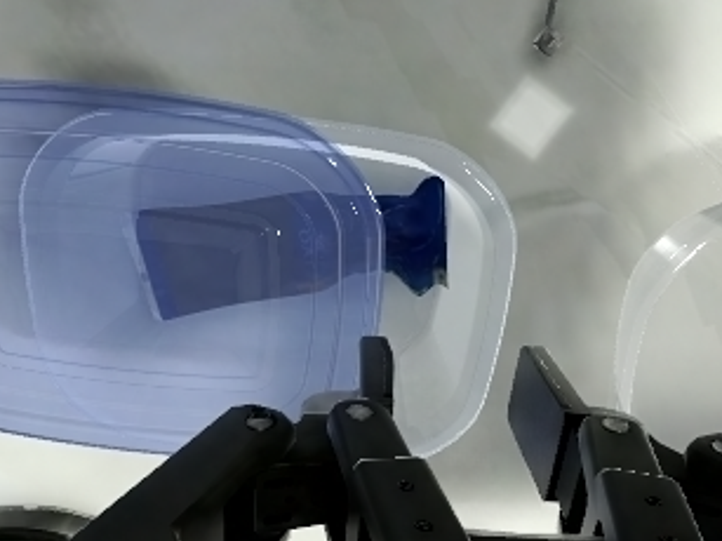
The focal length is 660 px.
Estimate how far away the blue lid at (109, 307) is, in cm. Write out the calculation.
Actual span ~ 11.8 cm
Edge pixels: (94, 446), (134, 87)
Span in the image = sqrt((134 - 94)**2 + (446 - 87)**2) = 361 px
Depth = focal length * actual span / span in the image = 660 * 11.8 / 361 = 21.6 cm
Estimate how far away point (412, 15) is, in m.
0.233
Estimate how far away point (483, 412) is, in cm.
30.4
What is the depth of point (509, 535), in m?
0.100
